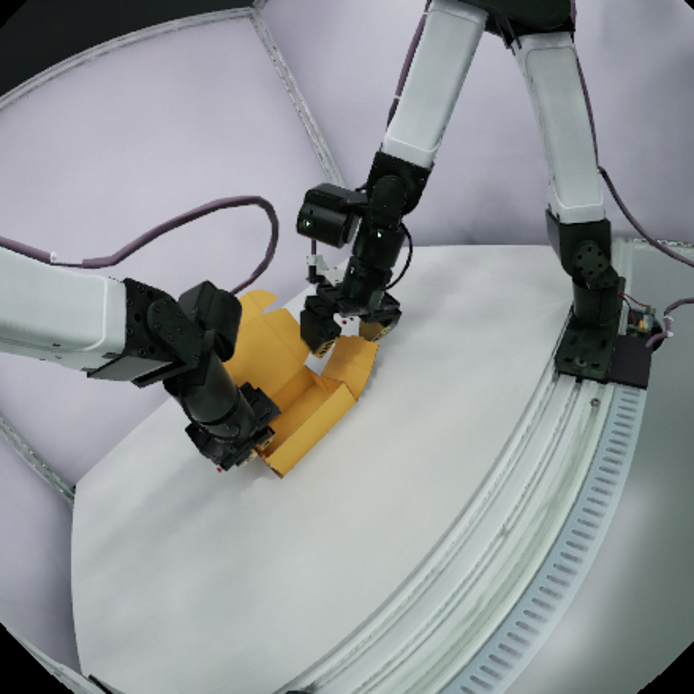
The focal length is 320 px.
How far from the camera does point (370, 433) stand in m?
0.38

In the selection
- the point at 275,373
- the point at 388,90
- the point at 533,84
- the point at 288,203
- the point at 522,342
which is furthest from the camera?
the point at 288,203

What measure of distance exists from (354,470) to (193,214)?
30.1 centimetres

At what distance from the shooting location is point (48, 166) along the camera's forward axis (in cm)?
42.7

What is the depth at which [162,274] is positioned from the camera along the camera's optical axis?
68.9cm

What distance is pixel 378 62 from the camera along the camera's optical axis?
54.4cm

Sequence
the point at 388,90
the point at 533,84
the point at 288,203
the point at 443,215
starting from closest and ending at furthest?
1. the point at 533,84
2. the point at 388,90
3. the point at 443,215
4. the point at 288,203

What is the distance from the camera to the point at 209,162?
688 mm

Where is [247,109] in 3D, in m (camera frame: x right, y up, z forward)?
(-0.293, 0.671, 0.703)

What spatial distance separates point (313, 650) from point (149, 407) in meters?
0.73

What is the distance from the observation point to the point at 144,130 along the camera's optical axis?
556mm

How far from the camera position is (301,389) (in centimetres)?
49.1

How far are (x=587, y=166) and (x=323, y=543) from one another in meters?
0.46

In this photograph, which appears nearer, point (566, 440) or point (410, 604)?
point (410, 604)

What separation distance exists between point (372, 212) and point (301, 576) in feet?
1.24

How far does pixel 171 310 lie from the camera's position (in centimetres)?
21.4

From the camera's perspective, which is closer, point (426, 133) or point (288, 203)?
point (426, 133)

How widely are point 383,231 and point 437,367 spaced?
0.20 m

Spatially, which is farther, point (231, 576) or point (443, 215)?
point (443, 215)

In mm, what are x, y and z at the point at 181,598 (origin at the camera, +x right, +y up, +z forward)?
(-199, -305, 264)

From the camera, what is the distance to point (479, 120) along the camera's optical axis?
51.0 centimetres

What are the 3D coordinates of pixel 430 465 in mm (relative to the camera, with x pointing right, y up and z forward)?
(86, -124, 309)

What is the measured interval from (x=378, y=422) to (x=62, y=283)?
35.4 cm
